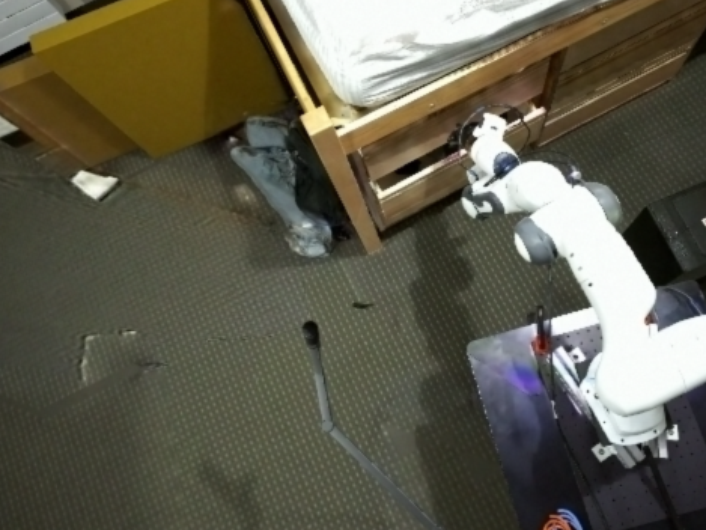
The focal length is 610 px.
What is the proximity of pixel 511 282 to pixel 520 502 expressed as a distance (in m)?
1.02

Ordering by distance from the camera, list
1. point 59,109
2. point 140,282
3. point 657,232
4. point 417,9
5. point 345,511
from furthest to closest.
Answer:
point 140,282, point 59,109, point 345,511, point 657,232, point 417,9

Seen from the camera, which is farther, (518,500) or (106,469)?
(106,469)

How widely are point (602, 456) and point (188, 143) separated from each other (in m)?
2.04

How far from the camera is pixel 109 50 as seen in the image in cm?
201.2

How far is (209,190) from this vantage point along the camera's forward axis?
258.9 cm

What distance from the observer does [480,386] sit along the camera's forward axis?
1486 mm

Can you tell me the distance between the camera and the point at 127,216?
8.602ft

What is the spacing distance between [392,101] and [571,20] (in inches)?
19.51

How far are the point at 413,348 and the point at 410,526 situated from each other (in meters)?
0.62

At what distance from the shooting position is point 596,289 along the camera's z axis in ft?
3.47

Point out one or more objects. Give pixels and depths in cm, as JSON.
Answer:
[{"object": "flat yellow panel", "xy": [142, 67], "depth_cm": 212.9}]

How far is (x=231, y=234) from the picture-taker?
252.2cm

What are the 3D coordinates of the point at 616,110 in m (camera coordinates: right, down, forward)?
(1.069, -0.626, 2.380)

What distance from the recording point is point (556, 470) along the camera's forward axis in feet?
4.62

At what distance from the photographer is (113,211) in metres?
2.64

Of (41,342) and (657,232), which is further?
(41,342)

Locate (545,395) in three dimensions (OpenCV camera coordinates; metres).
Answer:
(0.469, 0.317, 1.454)
